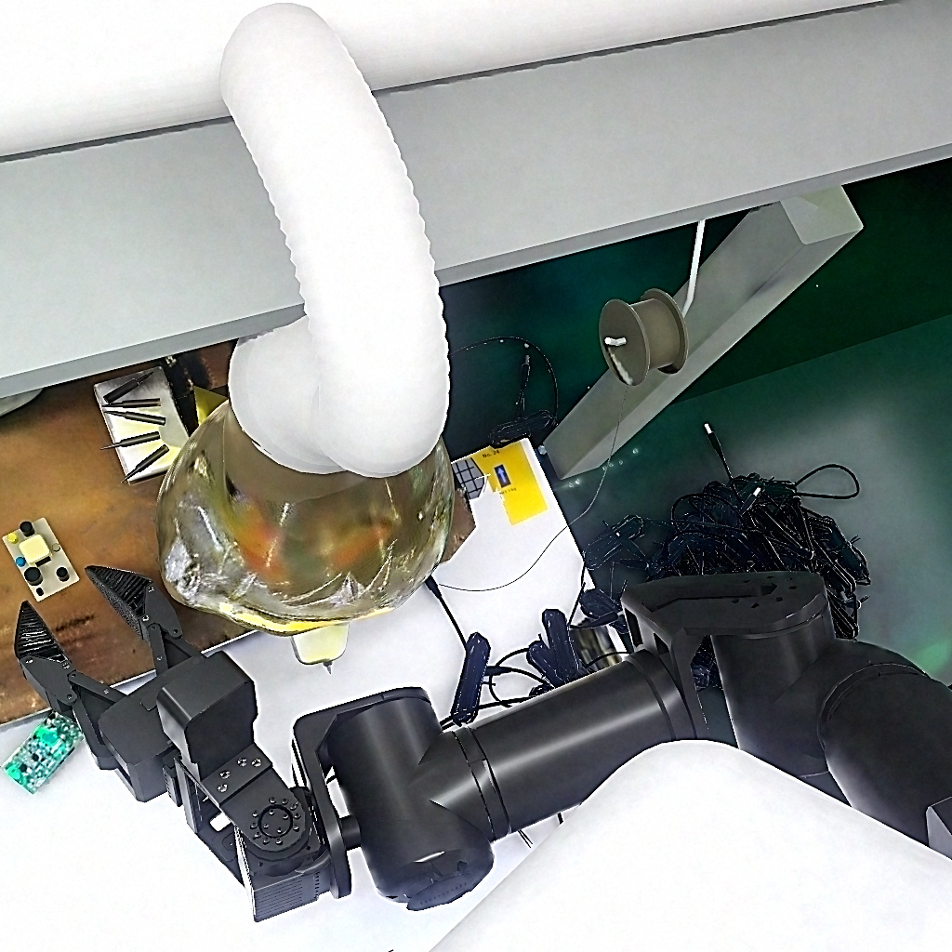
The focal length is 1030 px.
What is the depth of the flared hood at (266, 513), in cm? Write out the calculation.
Physical span ≈ 18.4 cm
Endpoints: (160, 489), (444, 554)
Span in pixels = √((444 - 160)² + (554 - 489)²) = 291 px
Depth = focal length × physical span / span in pixels = 1030 × 18.4 / 291 = 65.1 cm
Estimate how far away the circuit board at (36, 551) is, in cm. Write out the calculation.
Physical span ≈ 5.8 cm
Endpoints: (21, 524), (58, 591)
Span in pixels = √((58 - 21)² + (591 - 524)²) = 77 px
Depth = focal length × physical span / span in pixels = 1030 × 5.8 / 77 = 77.6 cm
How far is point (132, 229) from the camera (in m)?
0.49
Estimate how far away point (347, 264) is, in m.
0.41
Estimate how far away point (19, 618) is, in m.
0.72
